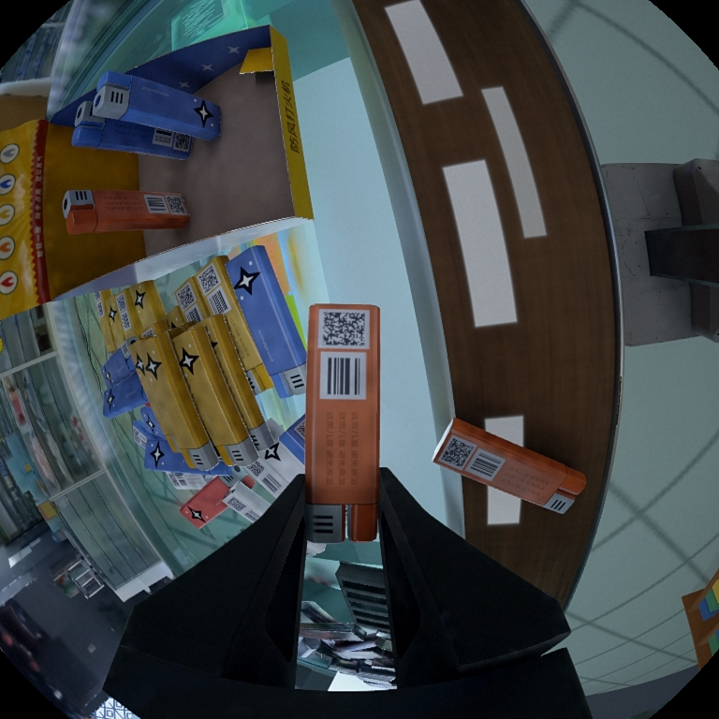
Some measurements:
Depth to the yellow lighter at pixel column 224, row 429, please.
roughly 16.2cm
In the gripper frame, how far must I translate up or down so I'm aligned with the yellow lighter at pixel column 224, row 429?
down by 1.7cm
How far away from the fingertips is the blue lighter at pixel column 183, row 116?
roughly 19.5cm
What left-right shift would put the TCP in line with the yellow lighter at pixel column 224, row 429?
left by 6.7cm
